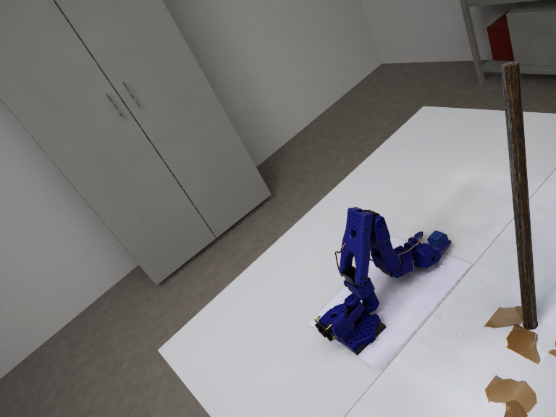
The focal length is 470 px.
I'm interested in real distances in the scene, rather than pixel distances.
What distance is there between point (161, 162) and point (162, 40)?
2.074ft

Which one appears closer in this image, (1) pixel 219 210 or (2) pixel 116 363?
(2) pixel 116 363

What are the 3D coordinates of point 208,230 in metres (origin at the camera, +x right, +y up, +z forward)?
(-0.420, -0.133, 2.821)

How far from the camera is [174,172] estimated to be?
8.577 feet

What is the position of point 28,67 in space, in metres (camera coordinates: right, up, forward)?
(-1.130, 0.638, 2.124)

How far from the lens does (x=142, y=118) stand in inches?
96.17

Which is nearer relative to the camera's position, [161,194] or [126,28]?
[126,28]

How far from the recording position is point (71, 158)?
232.0cm

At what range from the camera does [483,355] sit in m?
0.801

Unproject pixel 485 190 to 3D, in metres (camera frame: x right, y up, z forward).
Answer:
(0.494, 0.044, 1.117)

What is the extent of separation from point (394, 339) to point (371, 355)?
5.4 centimetres

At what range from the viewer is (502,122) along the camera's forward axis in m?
1.297

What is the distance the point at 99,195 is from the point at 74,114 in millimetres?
422

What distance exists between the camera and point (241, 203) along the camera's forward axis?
2.888 m

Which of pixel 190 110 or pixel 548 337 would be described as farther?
pixel 190 110

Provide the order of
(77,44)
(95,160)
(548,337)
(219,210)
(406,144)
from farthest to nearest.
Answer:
(219,210) → (95,160) → (77,44) → (406,144) → (548,337)

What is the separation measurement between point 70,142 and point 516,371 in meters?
2.164

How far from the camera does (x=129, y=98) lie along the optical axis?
2.385 m

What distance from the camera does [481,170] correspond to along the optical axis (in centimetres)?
117.9

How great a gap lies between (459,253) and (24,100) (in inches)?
79.45

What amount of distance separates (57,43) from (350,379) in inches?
79.87

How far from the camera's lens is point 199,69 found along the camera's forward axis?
99.48 inches

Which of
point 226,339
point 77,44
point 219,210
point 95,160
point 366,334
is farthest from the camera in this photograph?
point 219,210
